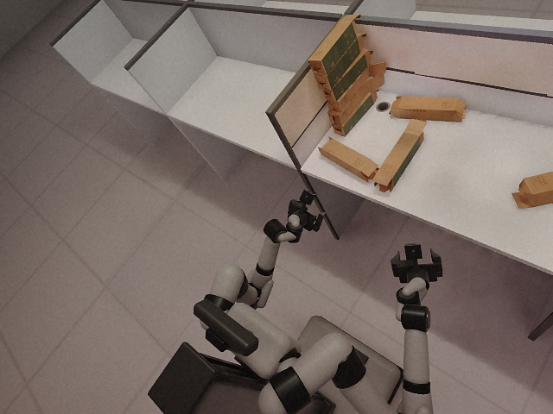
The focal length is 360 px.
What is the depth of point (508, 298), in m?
1.65
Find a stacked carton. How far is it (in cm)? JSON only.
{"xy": [355, 103], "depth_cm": 146.4}
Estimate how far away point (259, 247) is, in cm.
228.8
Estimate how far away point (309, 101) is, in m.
1.39
